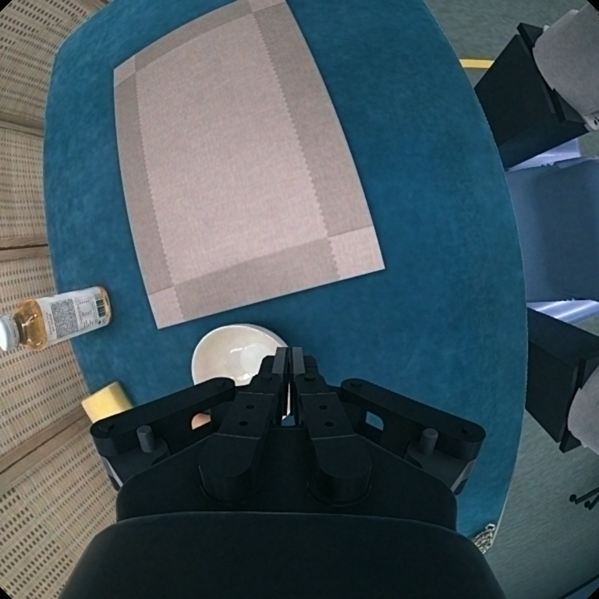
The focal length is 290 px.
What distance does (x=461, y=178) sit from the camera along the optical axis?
10.36 inches

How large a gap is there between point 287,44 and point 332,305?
33.7cm

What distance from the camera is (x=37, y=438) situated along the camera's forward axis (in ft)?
1.424

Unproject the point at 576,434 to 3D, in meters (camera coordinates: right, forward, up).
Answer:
(0.425, 0.255, -0.206)

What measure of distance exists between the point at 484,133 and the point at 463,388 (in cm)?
30.9

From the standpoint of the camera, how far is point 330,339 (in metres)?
0.320

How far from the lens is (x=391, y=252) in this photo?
292mm

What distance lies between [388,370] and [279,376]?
23.5 centimetres

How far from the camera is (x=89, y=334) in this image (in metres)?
0.388

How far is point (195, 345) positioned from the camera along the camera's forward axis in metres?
0.351

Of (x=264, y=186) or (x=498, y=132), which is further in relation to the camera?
(x=498, y=132)

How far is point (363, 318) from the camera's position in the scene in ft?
1.015

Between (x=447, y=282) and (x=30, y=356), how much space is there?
2.912 ft

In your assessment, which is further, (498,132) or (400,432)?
(498,132)

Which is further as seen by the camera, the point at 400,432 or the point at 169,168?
the point at 169,168

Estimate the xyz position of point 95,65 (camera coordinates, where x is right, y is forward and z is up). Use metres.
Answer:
(-0.378, 0.303, 0.434)

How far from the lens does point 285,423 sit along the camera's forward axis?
0.350 meters

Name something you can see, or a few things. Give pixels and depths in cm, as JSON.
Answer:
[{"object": "placemat", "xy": [307, 218], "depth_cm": 29.8}, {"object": "bottle", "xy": [77, 306], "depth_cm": 30.2}]
